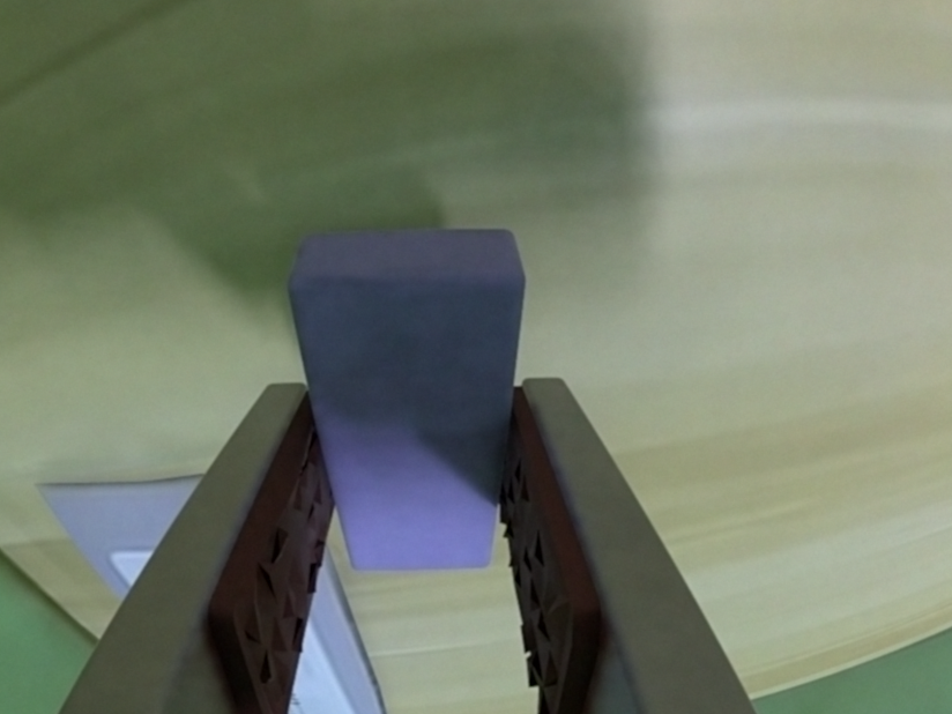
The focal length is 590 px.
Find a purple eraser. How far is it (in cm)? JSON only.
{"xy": [400, 497], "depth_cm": 7.2}
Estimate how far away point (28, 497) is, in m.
0.150
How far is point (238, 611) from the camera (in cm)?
3.7
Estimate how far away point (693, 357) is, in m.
0.125
